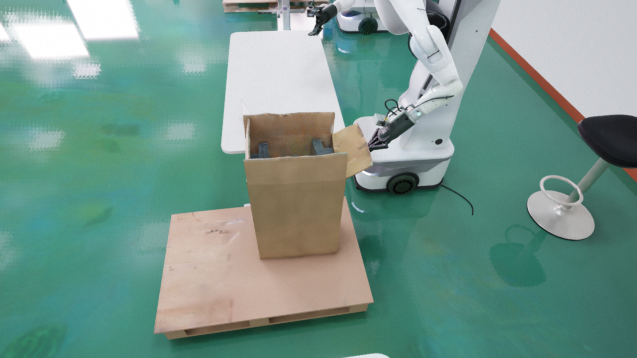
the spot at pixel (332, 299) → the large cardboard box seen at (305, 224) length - 0.4 metres
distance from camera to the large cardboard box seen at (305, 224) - 1.6 metres
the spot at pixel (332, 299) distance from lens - 1.7 metres
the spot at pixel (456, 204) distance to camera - 2.3 metres
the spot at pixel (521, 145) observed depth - 2.7 metres
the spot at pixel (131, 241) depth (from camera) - 2.0 metres
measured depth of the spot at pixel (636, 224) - 2.2 metres
